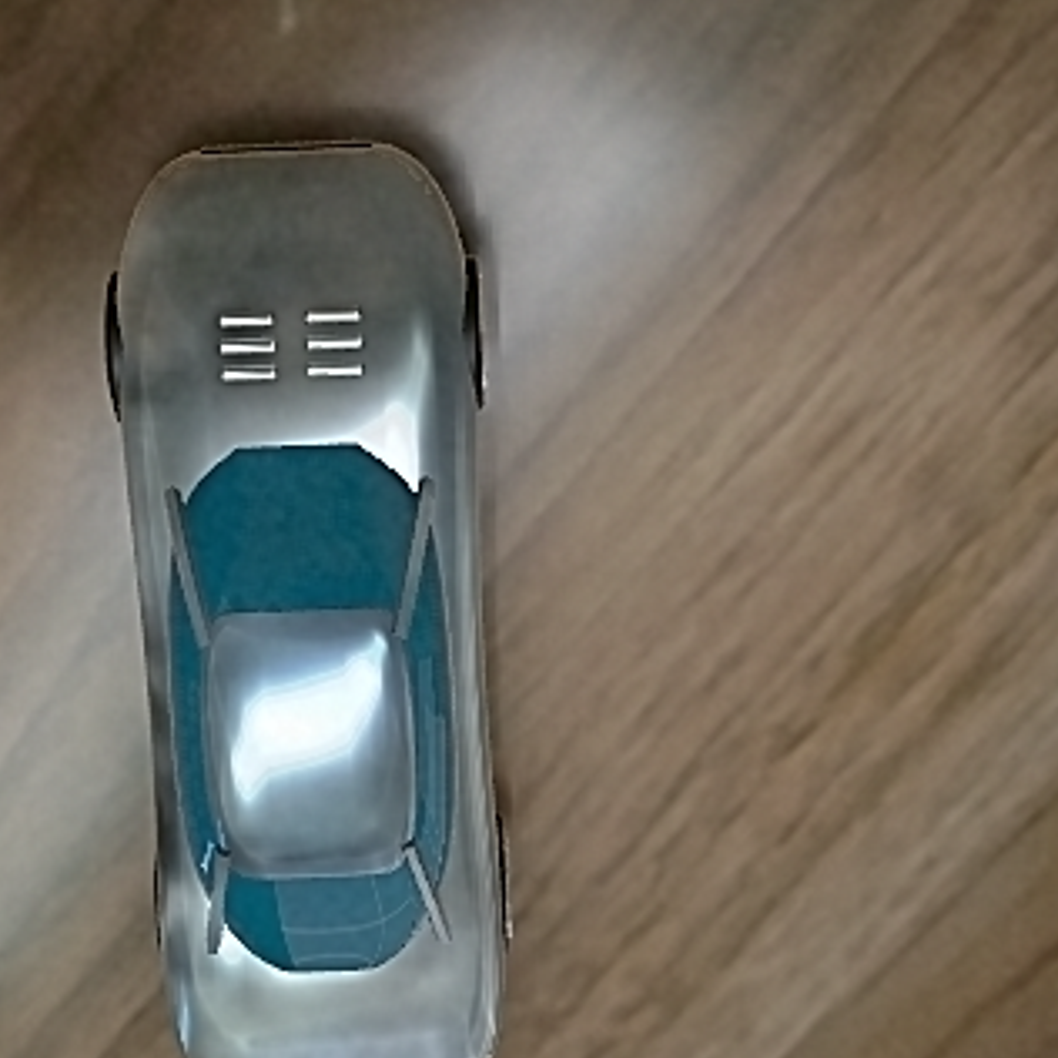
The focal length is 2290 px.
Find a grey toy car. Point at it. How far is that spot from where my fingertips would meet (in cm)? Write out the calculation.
Where the fingertips would meet: at (505, 715), depth ≈ 15.4 cm
Grey toy car: at (316, 550), depth ≈ 19.5 cm
Ahead = object depth - fingertip depth = 19.5 - 15.4 = 4.1 cm
Right of the fingertips ≈ -1.6 cm
Down from the fingertips ≈ -0.6 cm
Straight-line distance = √(ahead² + right² + down²) = √(4.1² + (-1.6)² + (-0.6)²) = 4.4 cm
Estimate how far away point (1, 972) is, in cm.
22.6
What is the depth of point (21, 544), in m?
0.21
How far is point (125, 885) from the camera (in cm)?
22.4
